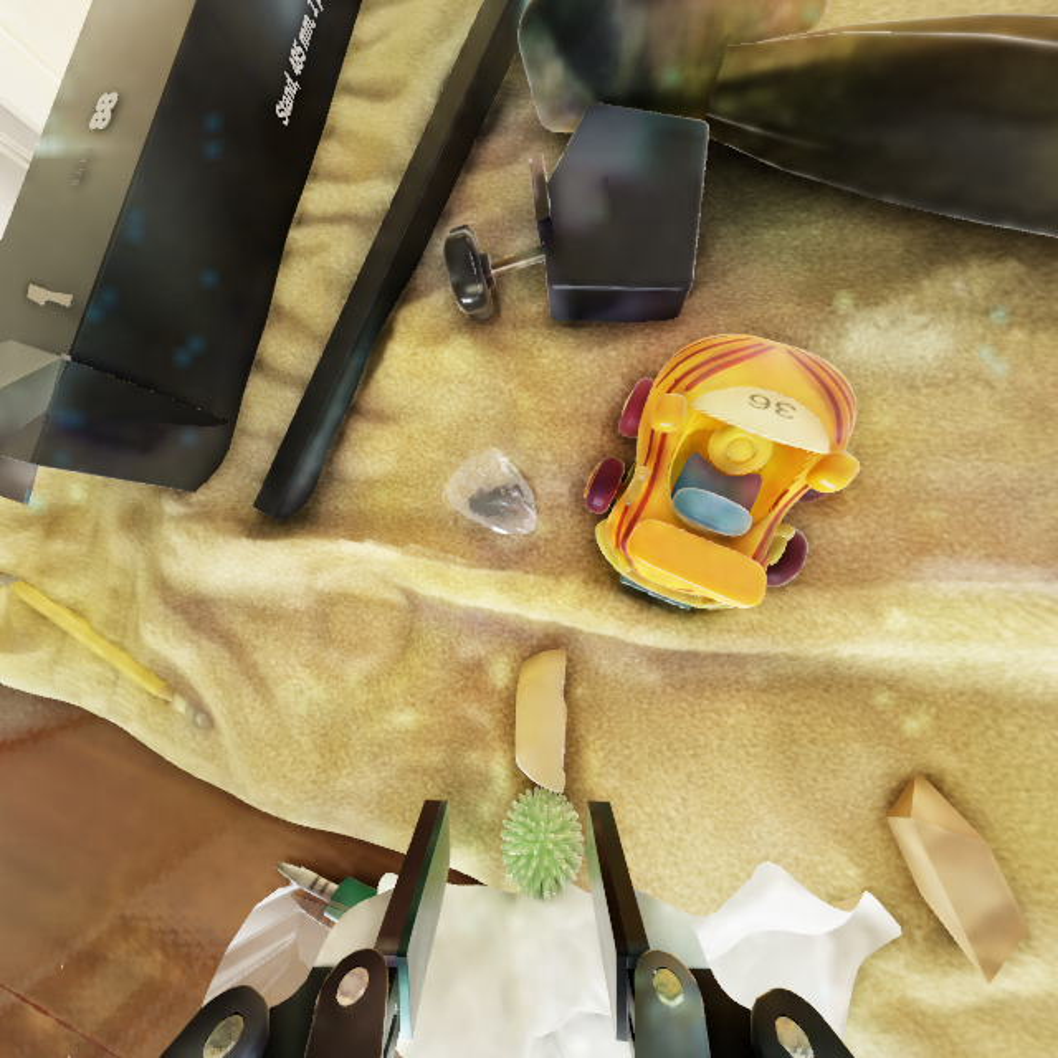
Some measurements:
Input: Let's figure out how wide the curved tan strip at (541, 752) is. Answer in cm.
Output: 2.3 centimeters
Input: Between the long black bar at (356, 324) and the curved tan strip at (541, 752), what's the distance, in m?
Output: 0.241 meters
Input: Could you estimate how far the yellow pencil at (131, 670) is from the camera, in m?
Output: 0.212 meters
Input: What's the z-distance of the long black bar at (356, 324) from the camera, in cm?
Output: 19.1 centimeters
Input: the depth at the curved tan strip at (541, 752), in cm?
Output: 16.2 centimeters
